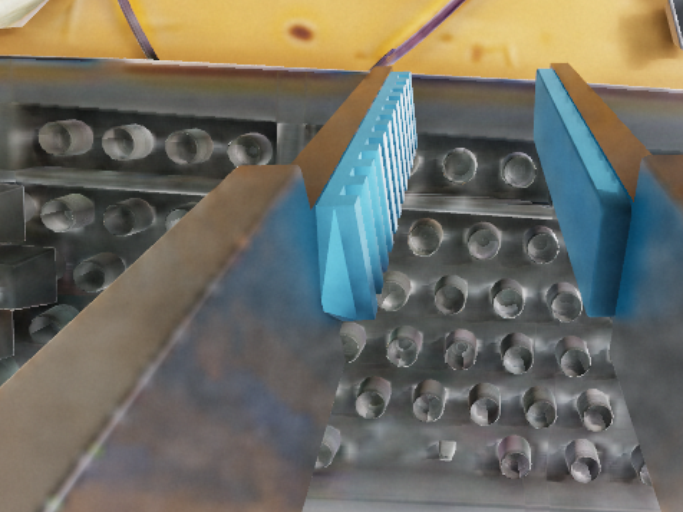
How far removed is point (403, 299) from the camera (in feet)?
0.503

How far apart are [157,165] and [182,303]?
0.481ft

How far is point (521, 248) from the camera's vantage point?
0.454 feet

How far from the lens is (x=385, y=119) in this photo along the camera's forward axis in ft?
0.201

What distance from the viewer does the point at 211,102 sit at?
0.142m

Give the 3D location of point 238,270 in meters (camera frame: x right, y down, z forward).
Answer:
(-0.006, 0.000, 0.034)

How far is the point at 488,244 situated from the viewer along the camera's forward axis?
14.0 centimetres

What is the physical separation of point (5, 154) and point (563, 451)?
0.203 meters

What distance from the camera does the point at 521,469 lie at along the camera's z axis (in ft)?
0.527

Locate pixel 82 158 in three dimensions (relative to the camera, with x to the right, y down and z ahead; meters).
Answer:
(-0.078, -0.036, 0.171)

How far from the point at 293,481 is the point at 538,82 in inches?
2.64

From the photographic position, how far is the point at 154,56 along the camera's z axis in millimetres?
161

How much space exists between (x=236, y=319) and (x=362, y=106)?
42mm

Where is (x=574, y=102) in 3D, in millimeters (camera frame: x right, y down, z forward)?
(34, -23, 55)

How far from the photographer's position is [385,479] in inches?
6.91

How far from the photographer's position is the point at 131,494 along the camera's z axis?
2.7 cm

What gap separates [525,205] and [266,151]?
0.275 ft
